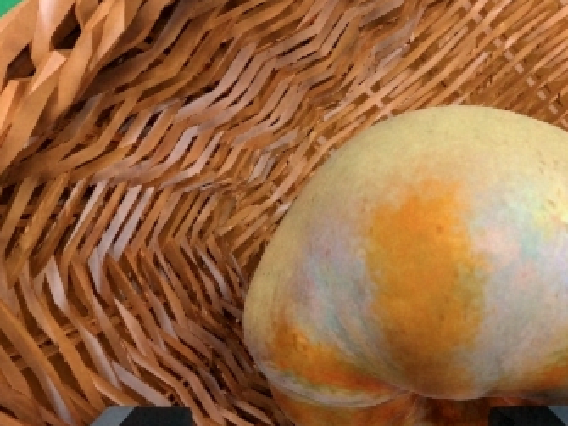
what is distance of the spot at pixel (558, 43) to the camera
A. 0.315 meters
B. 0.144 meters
B
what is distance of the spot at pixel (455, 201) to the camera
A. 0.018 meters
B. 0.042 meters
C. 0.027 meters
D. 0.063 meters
D
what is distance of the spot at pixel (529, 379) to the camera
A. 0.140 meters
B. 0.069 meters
B
